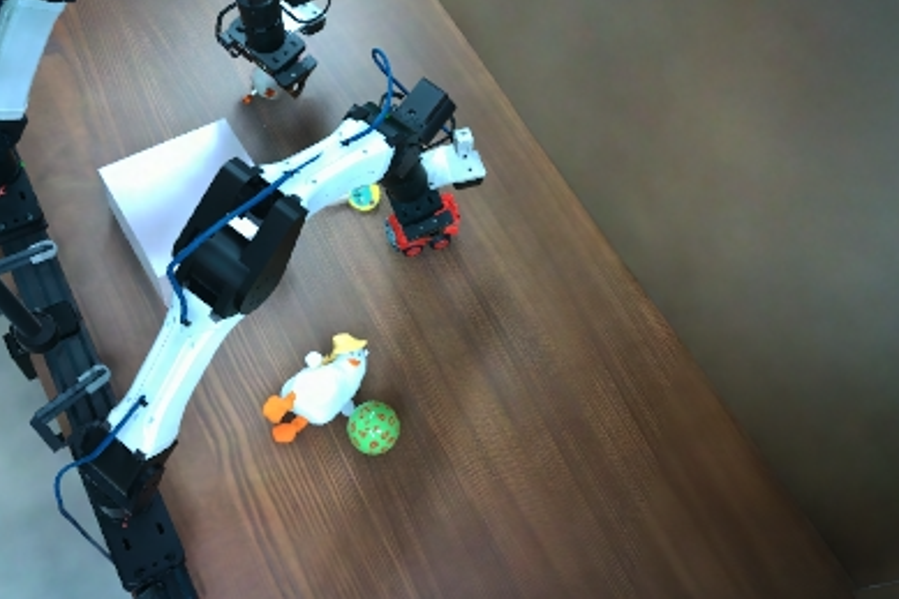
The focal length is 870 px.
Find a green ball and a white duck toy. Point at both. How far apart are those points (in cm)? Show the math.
Green ball: at (363, 431), depth ≈ 108.0 cm
White duck toy: at (336, 389), depth ≈ 109.2 cm
Gap across the image ≈ 6.1 cm
Depth gap = 109.2 − 108.0 = 1.2 cm
Distance = √(gap across the image² + depth gap²) = √(6.1² + 1.2²) = 6.2 cm
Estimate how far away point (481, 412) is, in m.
1.172
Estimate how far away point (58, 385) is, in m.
1.107
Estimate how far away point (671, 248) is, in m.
1.193
